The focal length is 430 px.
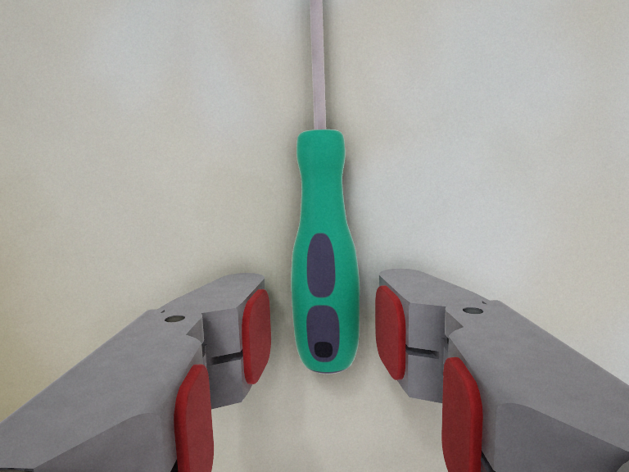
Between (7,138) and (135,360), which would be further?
(7,138)

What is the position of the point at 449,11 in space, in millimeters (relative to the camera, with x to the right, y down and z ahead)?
(57, -94, 181)

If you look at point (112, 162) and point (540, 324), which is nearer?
point (112, 162)

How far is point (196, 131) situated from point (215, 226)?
4.1cm

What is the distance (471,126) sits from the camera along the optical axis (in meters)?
0.190

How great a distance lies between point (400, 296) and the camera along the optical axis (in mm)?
151

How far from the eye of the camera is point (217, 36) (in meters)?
0.177

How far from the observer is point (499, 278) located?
203 mm

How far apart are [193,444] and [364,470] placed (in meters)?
0.147

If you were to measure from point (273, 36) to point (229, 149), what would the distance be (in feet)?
0.164

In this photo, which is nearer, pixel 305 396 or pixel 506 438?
pixel 506 438

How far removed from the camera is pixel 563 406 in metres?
0.079

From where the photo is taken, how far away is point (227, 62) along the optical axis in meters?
0.179

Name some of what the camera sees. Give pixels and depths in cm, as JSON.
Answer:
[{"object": "green screwdriver", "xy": [326, 284], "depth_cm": 17.1}]

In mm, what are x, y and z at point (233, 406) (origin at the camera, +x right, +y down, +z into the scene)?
(-39, 82, 205)

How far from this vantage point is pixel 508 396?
3.32 inches

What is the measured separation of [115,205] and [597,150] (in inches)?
8.51

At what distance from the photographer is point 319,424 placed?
21.0 centimetres
